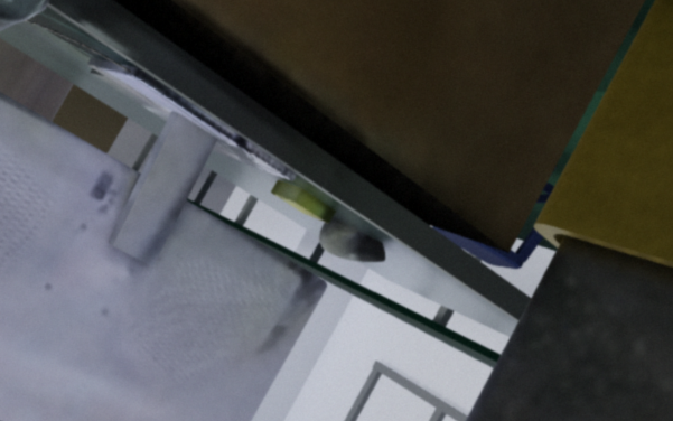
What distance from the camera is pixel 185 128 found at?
0.912 meters

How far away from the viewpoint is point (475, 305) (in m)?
1.328

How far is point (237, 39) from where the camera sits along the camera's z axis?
0.894 meters

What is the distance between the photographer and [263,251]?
1072mm

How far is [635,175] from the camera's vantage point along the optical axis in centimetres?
28.6

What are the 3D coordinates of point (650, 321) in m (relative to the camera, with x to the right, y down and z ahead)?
(0.101, 0.036, 0.267)

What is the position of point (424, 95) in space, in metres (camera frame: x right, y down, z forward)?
(0.113, -0.148, 1.055)

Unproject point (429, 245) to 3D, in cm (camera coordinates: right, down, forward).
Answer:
(11.8, 4.5, 105.0)

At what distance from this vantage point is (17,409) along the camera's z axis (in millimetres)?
934

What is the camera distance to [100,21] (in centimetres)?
76.2

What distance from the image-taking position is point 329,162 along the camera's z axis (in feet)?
3.080

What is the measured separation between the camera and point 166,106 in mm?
911
